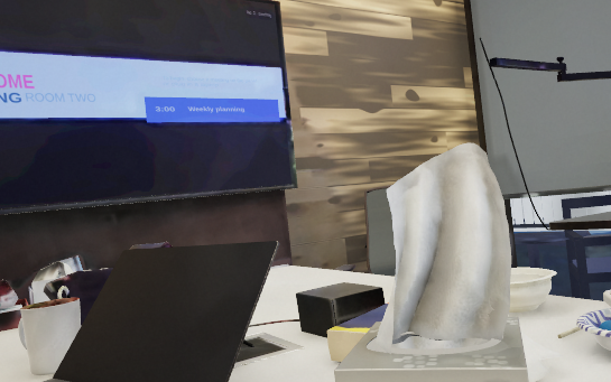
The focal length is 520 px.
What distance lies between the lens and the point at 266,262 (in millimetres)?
677

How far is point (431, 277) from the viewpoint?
14.08 inches

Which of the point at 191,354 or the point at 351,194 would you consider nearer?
the point at 191,354

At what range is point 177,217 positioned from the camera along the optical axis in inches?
71.97

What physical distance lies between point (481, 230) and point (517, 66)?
114.2 cm

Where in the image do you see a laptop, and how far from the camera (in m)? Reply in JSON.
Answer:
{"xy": [164, 329], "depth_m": 0.710}

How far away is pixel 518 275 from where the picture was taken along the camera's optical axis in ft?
3.197

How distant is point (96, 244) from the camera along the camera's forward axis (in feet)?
5.580

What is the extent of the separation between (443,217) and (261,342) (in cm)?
62.2

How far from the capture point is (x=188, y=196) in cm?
177.7

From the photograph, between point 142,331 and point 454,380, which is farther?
point 142,331

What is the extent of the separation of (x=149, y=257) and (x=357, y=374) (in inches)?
23.82

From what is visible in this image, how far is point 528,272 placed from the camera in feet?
3.159

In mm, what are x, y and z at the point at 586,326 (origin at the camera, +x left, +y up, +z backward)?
(-354, -171, -624)

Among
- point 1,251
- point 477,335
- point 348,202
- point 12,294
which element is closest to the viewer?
point 477,335

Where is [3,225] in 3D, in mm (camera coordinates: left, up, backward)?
(882, -102, -1586)

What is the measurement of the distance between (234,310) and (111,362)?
0.211 metres

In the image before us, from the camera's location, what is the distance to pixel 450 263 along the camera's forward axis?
339 mm
